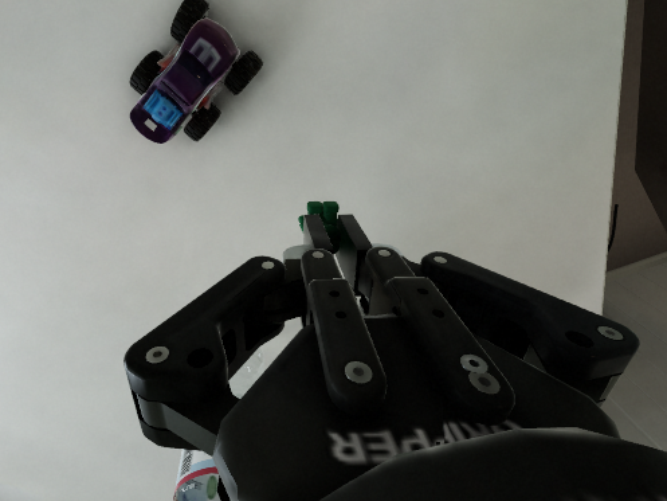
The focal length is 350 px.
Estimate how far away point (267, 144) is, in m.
0.26
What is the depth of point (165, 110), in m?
0.20
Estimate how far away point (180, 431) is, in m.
0.08
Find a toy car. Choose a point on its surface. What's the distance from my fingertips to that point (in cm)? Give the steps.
Where the fingertips would meet: pixel (327, 232), depth ≈ 17.1 cm
Toy car: pixel (177, 75), depth ≈ 19.1 cm
Ahead = object depth − fingertip depth = 19.1 − 17.1 = 2.0 cm
Right of the fingertips ≈ -7.8 cm
Down from the fingertips ≈ -8.5 cm
Total distance = √(ahead² + right² + down²) = √(2.0² + (-7.8)² + (-8.5)²) = 11.7 cm
